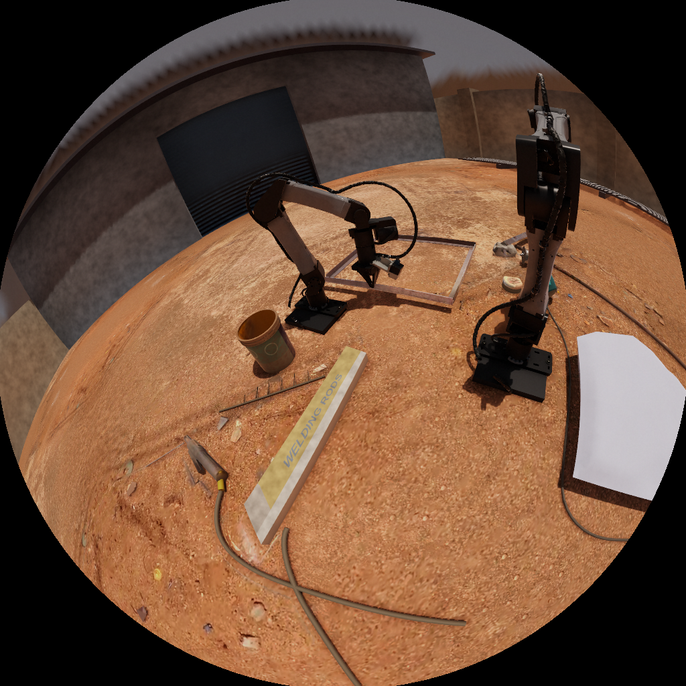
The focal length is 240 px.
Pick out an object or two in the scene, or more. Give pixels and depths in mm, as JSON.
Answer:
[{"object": "welding electrode holder", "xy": [212, 468], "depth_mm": 451}, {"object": "open cylindrical container", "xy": [270, 337], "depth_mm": 592}, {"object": "large flat white slab", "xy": [606, 359], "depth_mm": 300}]

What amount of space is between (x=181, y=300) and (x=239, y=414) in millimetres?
1303

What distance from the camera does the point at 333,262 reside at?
1074mm

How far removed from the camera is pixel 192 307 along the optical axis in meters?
1.243

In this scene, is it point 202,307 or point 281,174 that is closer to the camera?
point 281,174

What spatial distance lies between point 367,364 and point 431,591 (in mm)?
530

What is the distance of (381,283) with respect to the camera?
850mm

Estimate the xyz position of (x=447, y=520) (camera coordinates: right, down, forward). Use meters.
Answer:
(0.180, 0.308, 0.306)

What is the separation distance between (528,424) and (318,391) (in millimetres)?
476

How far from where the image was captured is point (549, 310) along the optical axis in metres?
0.536

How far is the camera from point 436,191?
1713mm

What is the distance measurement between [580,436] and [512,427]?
15.3 centimetres

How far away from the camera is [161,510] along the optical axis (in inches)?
15.99

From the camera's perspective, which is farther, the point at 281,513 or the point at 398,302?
the point at 398,302

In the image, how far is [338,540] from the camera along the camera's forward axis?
0.329 metres

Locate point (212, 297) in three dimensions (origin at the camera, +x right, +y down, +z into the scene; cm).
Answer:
(-76.0, -26.8, 123.6)

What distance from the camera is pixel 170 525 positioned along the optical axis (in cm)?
37.5

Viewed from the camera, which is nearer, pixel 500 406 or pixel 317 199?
pixel 500 406
